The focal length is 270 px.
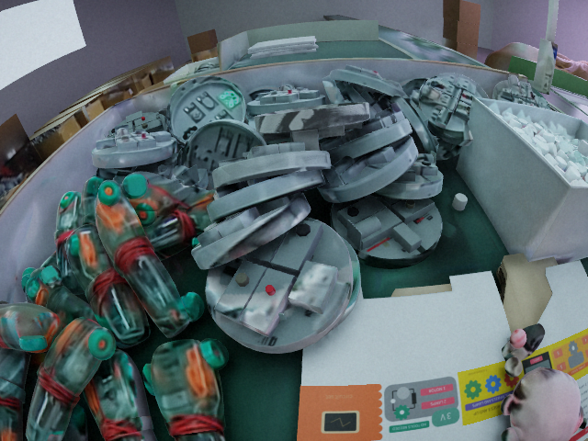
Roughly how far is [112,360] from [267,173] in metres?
0.20

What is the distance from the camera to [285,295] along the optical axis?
0.552ft

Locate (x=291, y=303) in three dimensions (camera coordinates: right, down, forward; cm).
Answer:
(-0.2, 5.5, 17.1)

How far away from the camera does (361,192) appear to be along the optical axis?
229 millimetres

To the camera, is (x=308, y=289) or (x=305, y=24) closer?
(x=308, y=289)

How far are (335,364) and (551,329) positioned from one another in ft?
0.64

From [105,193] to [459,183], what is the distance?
406 mm

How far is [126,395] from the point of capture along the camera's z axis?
0.461 feet

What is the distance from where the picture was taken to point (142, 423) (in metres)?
0.13

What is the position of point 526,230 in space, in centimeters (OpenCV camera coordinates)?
(22.6, 0.9, 18.7)

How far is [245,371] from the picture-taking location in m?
0.18

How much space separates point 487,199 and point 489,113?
0.334 feet

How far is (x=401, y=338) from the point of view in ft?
0.56

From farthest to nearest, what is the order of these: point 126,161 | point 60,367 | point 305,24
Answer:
point 305,24
point 126,161
point 60,367

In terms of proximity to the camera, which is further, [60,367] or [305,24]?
[305,24]

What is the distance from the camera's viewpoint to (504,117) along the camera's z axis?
0.24 m

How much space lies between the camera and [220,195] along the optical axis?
0.21 metres
